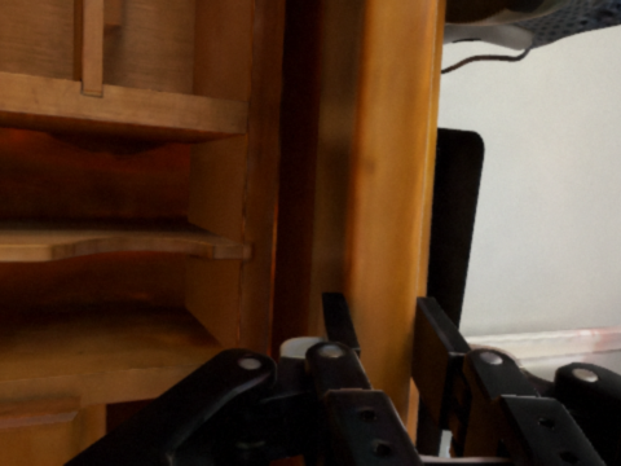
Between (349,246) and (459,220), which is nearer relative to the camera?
(349,246)

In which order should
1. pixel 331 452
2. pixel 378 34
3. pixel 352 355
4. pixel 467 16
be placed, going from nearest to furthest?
1. pixel 331 452
2. pixel 352 355
3. pixel 378 34
4. pixel 467 16

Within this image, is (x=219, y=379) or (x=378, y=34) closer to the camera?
(x=219, y=379)

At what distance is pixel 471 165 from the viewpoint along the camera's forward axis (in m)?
0.294

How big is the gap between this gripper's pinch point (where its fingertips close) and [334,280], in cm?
1.7

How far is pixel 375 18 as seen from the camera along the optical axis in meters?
0.147

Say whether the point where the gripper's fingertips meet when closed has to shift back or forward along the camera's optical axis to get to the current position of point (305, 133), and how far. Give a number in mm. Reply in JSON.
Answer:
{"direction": "forward", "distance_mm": 181}

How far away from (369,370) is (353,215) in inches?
1.73

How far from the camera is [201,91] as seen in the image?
388 millimetres

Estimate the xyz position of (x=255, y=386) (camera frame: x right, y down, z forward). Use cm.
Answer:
(-1.1, 3.0, 10.8)

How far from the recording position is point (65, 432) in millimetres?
255

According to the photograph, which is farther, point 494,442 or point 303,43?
point 303,43

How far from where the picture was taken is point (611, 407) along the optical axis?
0.366 ft

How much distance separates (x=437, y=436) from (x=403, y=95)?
0.232 metres

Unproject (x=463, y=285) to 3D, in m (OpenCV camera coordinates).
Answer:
(0.082, 0.028, 0.300)

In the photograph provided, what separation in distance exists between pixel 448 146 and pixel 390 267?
0.583 feet

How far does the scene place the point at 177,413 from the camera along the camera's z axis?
3.74 inches

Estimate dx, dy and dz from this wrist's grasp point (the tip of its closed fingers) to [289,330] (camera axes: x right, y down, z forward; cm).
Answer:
(-3.3, 3.8, 20.4)

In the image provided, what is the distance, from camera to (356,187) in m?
0.153

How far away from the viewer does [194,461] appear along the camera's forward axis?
0.308ft

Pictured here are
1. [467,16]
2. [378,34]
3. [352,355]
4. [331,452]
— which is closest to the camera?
[331,452]

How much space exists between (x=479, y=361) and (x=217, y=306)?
9.53 inches

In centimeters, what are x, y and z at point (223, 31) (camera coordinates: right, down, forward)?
(-5.4, -12.5, 34.0)

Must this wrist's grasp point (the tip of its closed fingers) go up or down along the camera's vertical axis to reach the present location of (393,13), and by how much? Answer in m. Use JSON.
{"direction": "up", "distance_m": 0.086}

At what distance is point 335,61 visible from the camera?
17.8 centimetres

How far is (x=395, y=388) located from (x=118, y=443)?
8.9 centimetres
